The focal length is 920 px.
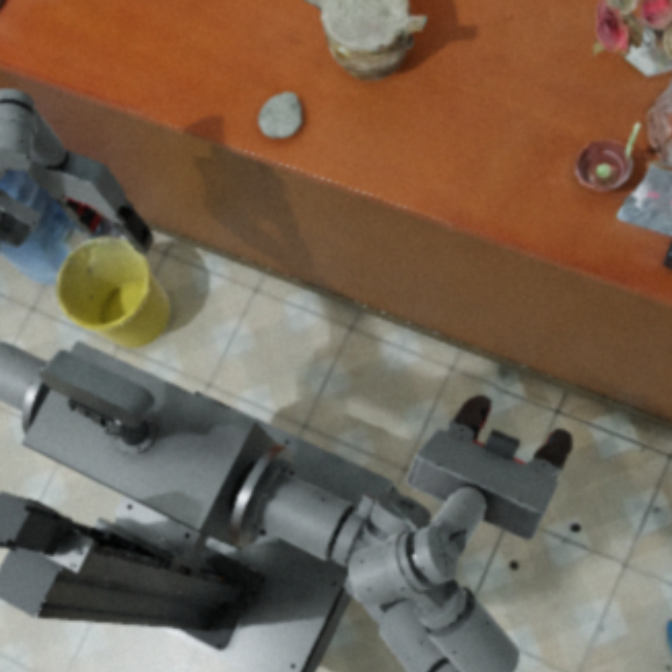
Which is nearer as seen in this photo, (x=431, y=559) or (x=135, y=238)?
(x=431, y=559)

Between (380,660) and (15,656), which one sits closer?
(380,660)

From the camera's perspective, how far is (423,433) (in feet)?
7.99

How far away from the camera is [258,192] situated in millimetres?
2110

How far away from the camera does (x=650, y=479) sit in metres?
2.30

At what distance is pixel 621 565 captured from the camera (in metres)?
2.24

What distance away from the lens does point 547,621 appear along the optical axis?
2.22 metres

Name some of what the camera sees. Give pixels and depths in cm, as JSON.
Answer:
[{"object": "round beige container", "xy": [351, 11], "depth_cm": 177.2}]

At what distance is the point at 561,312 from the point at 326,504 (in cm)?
84.2

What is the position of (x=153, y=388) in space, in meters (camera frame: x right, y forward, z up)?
(-0.274, 1.382, -0.080)

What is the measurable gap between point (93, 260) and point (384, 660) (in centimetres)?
133.1

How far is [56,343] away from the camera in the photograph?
8.861 feet

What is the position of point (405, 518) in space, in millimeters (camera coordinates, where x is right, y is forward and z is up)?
(98, 1279, -258)

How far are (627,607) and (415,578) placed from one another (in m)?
1.44

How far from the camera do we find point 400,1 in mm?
1769

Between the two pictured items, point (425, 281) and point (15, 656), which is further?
point (15, 656)

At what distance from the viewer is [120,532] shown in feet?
4.95

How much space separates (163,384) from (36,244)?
1302 mm
